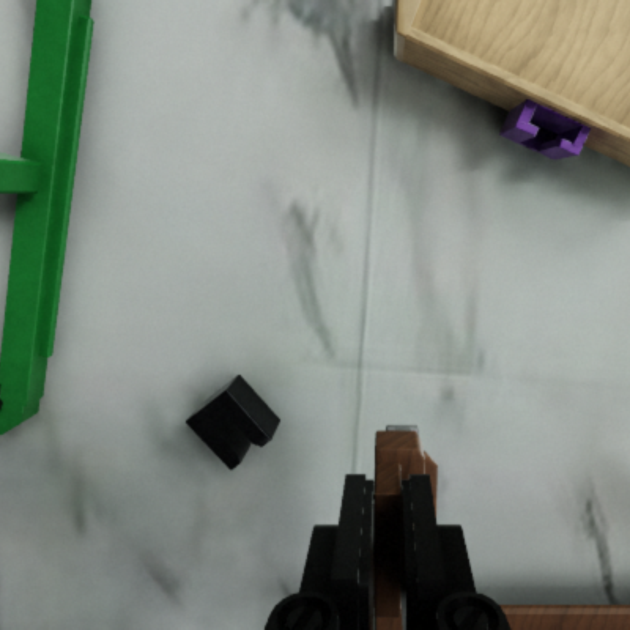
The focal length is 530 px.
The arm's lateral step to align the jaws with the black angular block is 71 millimetres to the left.
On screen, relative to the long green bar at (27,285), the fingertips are lower.
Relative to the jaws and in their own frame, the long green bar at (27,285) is 147 millimetres to the left, 47 millimetres up and 92 millimetres forward.
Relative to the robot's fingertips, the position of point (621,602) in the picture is lower.
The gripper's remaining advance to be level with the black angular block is 83 millimetres.
